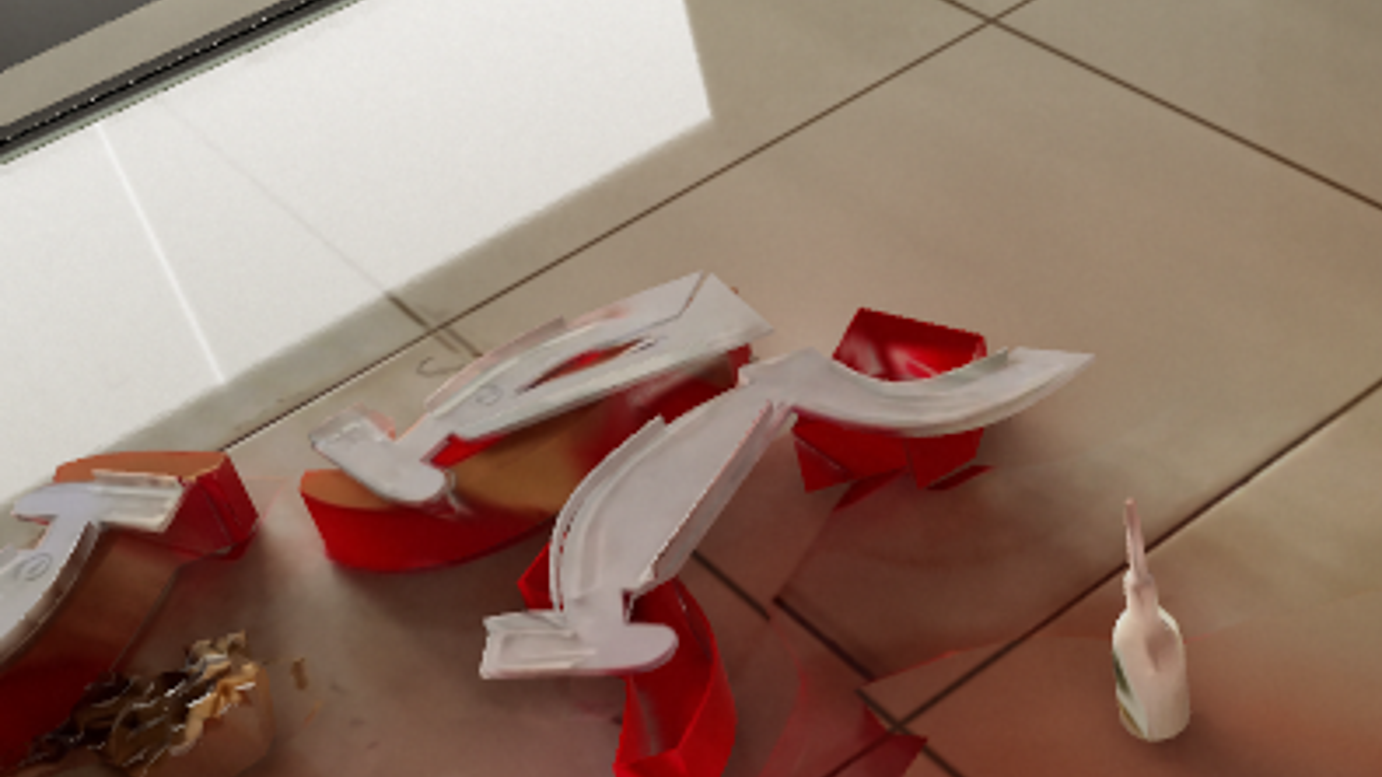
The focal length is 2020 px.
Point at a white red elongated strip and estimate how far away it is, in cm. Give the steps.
Position in the image: (512, 383)
Endpoints: (348, 475), (727, 288)
Span in pixels = √((727 − 348)² + (475 − 288)²) = 423 px
True span ≈ 21.1 cm
Distance from the camera = focal length × true span / span in pixels = 2020 × 21.1 / 423 = 100.8 cm
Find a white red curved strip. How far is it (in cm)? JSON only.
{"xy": [663, 498], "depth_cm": 91.7}
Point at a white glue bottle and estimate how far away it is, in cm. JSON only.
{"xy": [1159, 680], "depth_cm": 80.5}
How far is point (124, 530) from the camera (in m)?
0.96
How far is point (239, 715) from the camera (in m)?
0.88
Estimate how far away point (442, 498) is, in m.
0.95
